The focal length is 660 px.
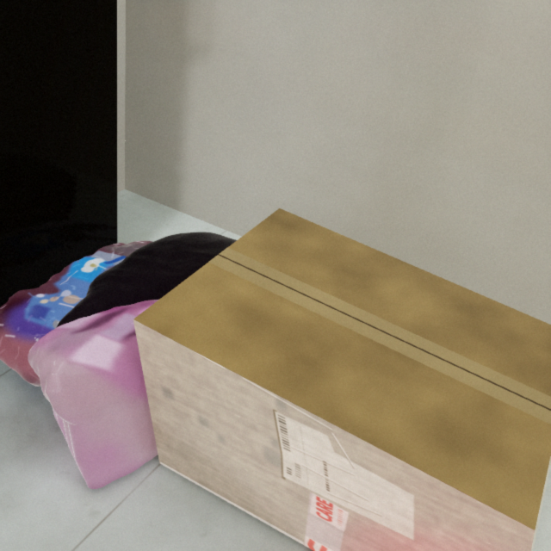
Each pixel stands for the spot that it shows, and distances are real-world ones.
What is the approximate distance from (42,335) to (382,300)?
52.4cm

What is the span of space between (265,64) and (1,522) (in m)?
0.957

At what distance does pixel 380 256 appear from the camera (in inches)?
38.69

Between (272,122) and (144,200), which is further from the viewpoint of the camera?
(144,200)

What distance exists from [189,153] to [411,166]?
0.539 metres

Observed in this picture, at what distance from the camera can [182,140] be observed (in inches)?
60.37

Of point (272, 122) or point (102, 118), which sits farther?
point (272, 122)

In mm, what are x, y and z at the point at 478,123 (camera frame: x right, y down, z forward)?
(363, -272, 1177)

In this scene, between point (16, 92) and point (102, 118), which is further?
point (102, 118)

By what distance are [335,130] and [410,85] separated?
7.10 inches

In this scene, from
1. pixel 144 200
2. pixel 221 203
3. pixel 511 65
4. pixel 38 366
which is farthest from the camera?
pixel 144 200

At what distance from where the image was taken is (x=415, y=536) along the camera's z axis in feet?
2.386

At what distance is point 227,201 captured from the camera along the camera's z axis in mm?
1539

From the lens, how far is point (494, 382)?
2.593 ft

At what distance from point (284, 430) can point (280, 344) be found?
0.324 feet

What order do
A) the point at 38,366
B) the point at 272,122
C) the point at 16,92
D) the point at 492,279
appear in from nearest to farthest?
the point at 38,366 < the point at 16,92 < the point at 492,279 < the point at 272,122

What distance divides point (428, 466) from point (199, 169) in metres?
1.039

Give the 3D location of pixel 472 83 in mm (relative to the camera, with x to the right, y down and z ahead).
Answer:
(345, -337, 1154)

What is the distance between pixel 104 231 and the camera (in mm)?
1300

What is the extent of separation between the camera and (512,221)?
1.219 metres

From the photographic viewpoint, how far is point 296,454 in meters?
0.751

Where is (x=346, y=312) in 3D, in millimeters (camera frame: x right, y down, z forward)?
(92, 48, 849)

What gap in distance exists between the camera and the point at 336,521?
31.27 inches
